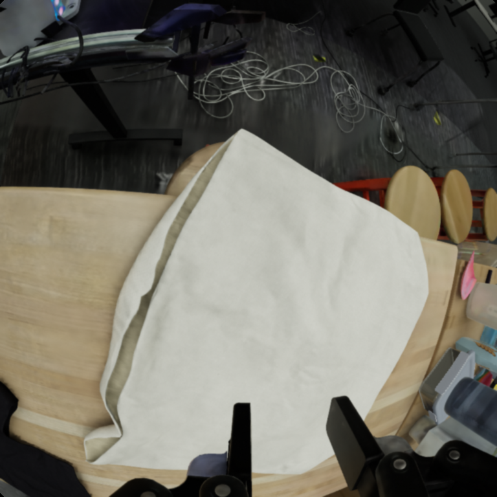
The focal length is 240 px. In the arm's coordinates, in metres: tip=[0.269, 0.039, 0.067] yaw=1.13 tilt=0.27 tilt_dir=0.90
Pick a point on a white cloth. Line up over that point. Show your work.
White cloth: at (263, 250)
Going straight down, the gripper lands at: (231, 314)
Gap right in the image ~ 0.026 m
Gap up in the image ~ 0.054 m
Image right, in the arm's axes = (cos(yaw), sin(yaw)) = (cos(1.13), sin(1.13)) = (0.427, 0.904)
Image up, in the arm's axes = (-sin(yaw), cos(yaw)) = (-0.904, 0.427)
Move = gap right * image right + gap up * image up = 0.026 * (0.427, 0.904) + 0.054 * (-0.904, 0.427) = (-0.038, 0.047) m
Target = tip + move = (0.269, 0.039) + (-0.038, 0.047) = (0.231, 0.086) m
Length of the move = sqrt((-0.038)**2 + 0.047**2) = 0.060 m
Lined up to begin with (within 0.02 m)? 0.060 >= 0.02, so no
